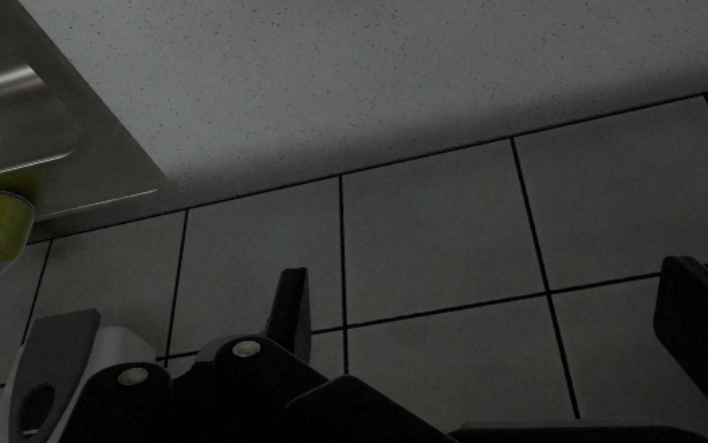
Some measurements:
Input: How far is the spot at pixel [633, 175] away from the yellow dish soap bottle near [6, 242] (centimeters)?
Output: ~68.6cm.
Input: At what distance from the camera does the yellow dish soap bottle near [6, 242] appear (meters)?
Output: ~0.741m.
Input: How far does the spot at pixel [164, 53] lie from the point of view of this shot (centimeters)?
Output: ~62.1cm.
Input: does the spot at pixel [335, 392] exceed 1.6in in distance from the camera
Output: Yes.
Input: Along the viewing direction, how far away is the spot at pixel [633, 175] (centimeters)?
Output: ~65.2cm.
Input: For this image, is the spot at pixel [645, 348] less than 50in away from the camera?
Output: Yes.
